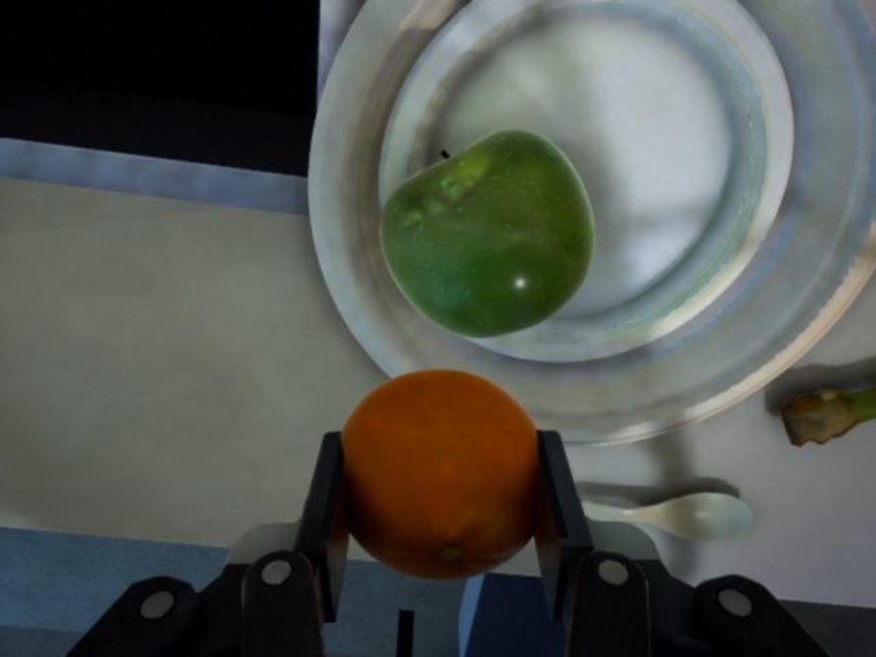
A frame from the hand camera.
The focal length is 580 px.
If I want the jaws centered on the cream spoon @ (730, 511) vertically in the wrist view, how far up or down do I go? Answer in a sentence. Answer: To bring the jaws onto the cream spoon vertically in the wrist view, the gripper should travel 13.6 cm down.
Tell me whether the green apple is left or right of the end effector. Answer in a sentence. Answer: Relative to my fingers, the green apple is on my right.
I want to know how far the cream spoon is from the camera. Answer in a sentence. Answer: The cream spoon has a depth from the camera of 31.1 cm.
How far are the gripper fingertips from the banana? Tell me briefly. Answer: Straight-line range from the fingertips to the banana: 20.7 cm.
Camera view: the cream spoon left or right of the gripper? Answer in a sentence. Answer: With respect to the fingers, the cream spoon is located on the right.
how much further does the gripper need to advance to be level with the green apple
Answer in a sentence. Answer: The remaining forward travel before the fingers are even with the green apple is 4.5 cm.
